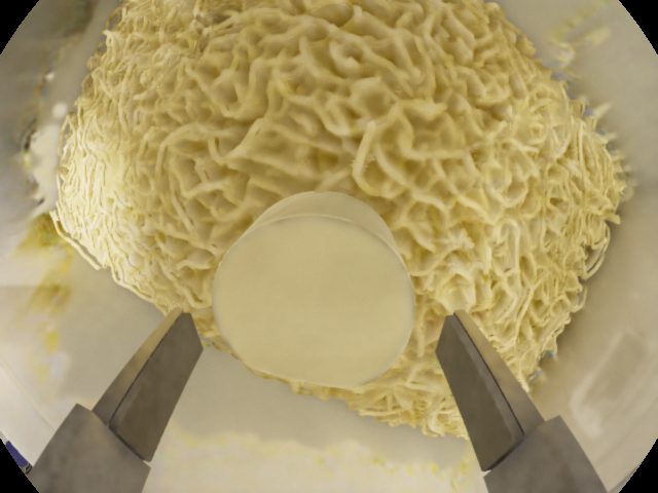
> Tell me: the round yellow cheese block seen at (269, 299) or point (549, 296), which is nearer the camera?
the round yellow cheese block seen at (269, 299)
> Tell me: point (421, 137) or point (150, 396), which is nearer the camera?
point (150, 396)
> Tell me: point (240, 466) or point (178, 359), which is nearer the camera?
point (178, 359)
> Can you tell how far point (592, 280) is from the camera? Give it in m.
0.127m
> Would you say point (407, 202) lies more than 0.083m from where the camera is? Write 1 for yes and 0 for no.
1
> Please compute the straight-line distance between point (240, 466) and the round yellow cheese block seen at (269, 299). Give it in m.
0.089m
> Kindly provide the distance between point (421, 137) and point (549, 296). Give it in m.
0.141m
